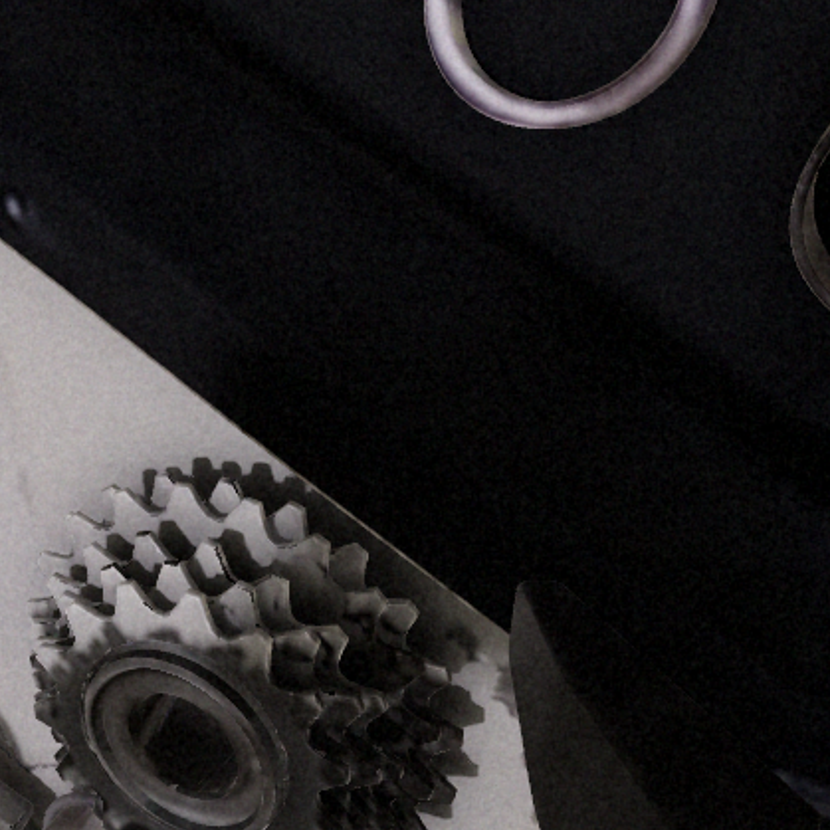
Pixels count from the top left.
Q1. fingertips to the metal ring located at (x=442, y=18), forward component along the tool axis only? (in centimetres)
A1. 6.0 centimetres

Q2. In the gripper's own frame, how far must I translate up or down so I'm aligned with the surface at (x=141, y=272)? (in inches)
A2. up 0.7 inches

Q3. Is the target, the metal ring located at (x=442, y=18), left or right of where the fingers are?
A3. right

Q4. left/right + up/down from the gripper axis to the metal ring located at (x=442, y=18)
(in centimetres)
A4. right 2.7 centimetres and up 5.1 centimetres

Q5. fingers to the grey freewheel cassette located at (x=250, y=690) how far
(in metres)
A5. 0.068 metres

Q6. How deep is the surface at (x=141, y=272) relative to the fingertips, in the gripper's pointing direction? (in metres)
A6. 0.052 metres

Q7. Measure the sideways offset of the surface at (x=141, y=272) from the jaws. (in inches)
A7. left 0.6 inches

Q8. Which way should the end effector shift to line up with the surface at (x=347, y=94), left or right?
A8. right

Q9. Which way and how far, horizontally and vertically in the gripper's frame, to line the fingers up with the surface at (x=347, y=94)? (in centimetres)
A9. right 1.5 centimetres and up 3.9 centimetres

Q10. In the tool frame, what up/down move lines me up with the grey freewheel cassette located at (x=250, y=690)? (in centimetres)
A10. down 5.3 centimetres

